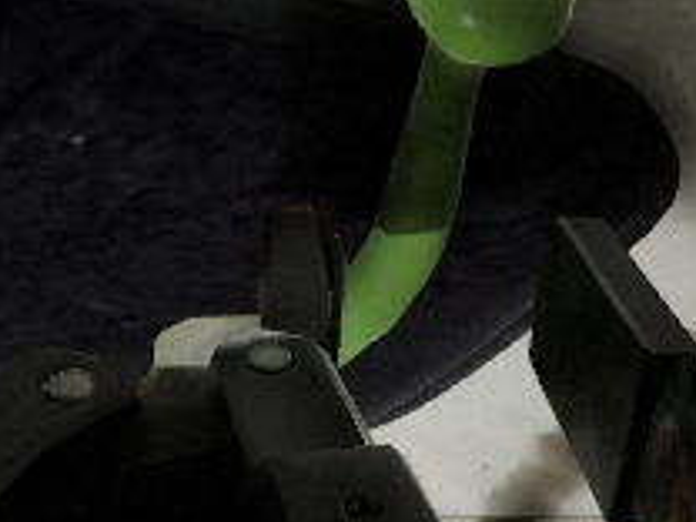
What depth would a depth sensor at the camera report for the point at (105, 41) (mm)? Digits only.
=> 170
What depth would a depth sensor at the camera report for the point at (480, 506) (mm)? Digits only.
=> 411
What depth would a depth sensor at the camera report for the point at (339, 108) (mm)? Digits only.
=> 183
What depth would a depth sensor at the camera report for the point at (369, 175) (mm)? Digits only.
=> 190
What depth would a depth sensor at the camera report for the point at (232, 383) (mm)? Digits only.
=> 118
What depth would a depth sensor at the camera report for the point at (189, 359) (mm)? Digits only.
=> 132
